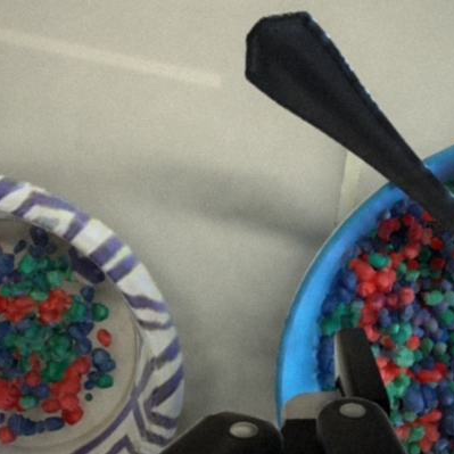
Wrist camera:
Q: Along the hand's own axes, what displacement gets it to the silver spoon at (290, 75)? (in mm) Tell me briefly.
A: Move 26 millimetres left, 63 millimetres up and 44 millimetres forward.
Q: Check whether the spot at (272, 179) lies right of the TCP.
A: No.
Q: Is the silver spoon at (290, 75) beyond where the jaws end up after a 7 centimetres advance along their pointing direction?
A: No.
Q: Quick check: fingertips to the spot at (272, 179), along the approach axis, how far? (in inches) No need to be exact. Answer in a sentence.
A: The axial distance from the jaws to the spot at (272, 179) is 5 inches.
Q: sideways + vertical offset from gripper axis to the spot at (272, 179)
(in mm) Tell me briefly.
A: You'd move 30 millimetres left and 19 millimetres up.
